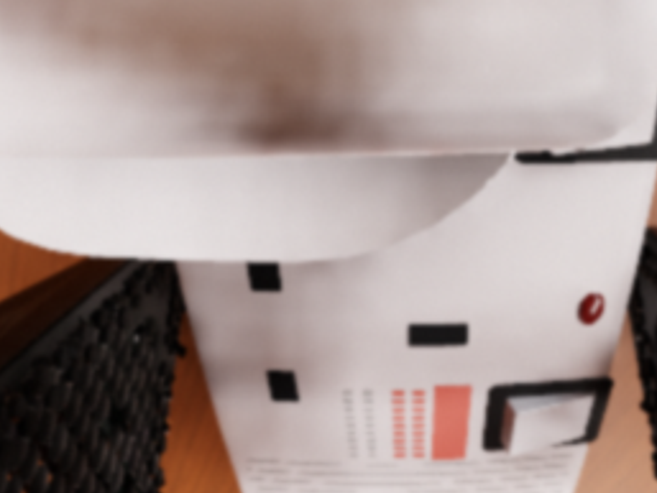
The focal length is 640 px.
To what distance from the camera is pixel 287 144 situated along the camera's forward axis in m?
0.030

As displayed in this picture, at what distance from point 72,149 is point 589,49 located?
0.026 m

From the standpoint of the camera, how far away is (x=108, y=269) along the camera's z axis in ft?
0.264

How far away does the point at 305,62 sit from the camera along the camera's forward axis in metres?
0.026

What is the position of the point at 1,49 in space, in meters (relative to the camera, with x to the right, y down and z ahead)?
(-0.016, -0.008, 0.027)

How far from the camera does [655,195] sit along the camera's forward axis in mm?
112

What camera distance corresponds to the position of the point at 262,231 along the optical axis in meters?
0.048

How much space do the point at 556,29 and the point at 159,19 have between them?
1.7 cm

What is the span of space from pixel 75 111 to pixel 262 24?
11 mm

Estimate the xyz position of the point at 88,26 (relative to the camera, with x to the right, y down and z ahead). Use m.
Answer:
(-0.011, -0.009, 0.026)

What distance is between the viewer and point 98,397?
0.074 m

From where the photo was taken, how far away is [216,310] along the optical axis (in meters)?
0.088

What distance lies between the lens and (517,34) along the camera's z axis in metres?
0.024

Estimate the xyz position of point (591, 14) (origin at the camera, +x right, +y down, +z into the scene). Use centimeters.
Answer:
(1.1, -0.9, 2.3)

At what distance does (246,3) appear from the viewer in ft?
0.082
